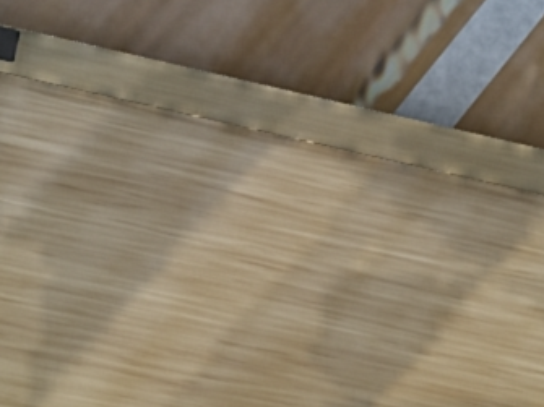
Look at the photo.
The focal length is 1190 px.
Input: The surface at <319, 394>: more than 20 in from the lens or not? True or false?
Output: false
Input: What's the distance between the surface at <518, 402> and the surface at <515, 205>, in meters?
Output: 0.040 m
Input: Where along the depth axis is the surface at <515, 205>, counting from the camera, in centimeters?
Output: 24.0 cm
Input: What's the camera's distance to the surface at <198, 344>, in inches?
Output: 9.3 in
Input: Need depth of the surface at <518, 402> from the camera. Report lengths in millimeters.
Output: 240 mm
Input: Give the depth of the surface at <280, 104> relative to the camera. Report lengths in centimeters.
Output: 23.5 cm
